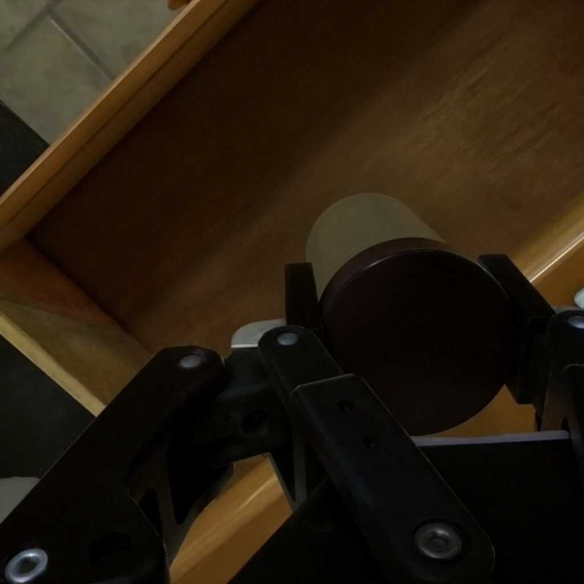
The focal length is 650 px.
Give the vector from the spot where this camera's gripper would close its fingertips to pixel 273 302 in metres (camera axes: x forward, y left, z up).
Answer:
(0.384, 0.042, -0.009)

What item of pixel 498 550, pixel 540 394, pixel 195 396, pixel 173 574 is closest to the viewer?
pixel 498 550

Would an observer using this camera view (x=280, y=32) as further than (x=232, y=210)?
No

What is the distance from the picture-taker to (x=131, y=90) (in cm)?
37.1

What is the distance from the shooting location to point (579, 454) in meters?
0.090

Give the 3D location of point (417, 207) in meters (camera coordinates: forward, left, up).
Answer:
(0.537, -0.103, 0.069)

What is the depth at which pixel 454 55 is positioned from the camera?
1.653 ft

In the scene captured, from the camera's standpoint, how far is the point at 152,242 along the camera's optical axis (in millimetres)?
535

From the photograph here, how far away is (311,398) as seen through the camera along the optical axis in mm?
98

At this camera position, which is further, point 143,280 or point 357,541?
point 143,280

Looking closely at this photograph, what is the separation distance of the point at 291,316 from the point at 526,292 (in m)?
0.052

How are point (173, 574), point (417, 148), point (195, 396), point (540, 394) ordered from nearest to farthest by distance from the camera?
point (195, 396)
point (540, 394)
point (173, 574)
point (417, 148)

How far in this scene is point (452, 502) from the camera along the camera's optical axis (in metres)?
0.078

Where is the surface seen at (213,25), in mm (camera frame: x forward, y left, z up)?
(399, 48, 164)

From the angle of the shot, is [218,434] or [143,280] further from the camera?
[143,280]

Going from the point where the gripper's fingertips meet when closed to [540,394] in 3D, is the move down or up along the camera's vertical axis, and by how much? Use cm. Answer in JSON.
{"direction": "down", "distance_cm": 2.1}

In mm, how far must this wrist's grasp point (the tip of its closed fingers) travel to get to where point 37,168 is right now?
283

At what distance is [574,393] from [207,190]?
1.481 feet

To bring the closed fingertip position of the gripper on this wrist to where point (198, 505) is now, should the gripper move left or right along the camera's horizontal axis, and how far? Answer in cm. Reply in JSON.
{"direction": "left", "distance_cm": 4.3}

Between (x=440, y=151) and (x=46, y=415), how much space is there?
100.6 cm

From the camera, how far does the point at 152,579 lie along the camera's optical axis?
76 millimetres

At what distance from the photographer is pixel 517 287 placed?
145 mm

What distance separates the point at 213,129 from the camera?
0.511 metres

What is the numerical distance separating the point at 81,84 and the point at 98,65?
1.67 inches

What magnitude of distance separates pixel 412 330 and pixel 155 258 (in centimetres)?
42.4

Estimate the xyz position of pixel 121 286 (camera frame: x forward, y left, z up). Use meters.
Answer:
(0.545, 0.143, 0.005)

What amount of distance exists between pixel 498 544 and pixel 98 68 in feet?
3.733
